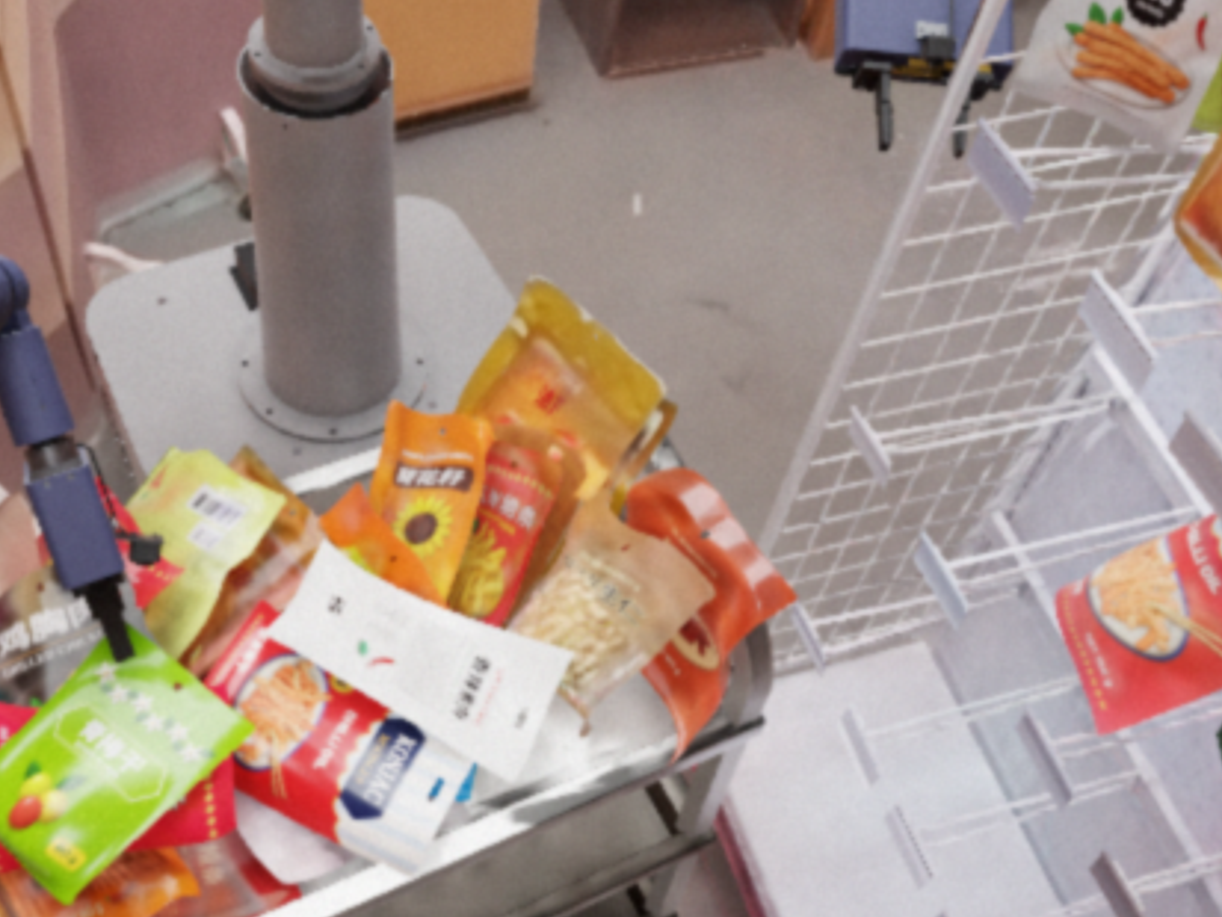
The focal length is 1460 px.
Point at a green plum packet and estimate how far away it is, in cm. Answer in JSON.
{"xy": [113, 761], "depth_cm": 111.0}
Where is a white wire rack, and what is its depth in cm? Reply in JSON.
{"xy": [980, 764], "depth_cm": 186.1}
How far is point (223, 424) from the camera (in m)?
1.864
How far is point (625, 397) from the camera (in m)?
1.282
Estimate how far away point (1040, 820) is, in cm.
179.6
